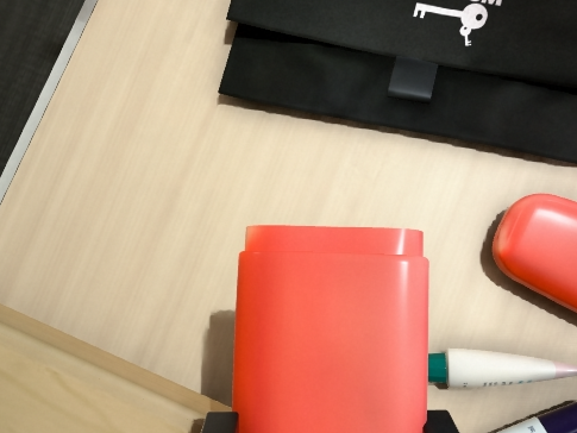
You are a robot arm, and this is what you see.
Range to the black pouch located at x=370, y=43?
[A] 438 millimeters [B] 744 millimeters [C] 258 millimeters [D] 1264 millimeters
[C]
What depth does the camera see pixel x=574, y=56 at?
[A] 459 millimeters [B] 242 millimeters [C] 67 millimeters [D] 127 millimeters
[B]
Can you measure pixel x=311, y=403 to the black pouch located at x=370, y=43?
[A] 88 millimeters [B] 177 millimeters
[B]
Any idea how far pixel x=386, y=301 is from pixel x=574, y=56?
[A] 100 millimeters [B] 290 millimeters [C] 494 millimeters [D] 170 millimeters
[D]
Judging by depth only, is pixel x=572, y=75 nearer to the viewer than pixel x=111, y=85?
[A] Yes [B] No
[A]
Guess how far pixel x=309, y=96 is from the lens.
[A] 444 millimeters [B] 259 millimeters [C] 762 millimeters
[B]
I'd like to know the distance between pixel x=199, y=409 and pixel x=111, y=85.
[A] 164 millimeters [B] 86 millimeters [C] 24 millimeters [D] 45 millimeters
[A]
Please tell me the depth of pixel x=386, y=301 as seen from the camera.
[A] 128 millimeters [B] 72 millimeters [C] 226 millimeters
[A]
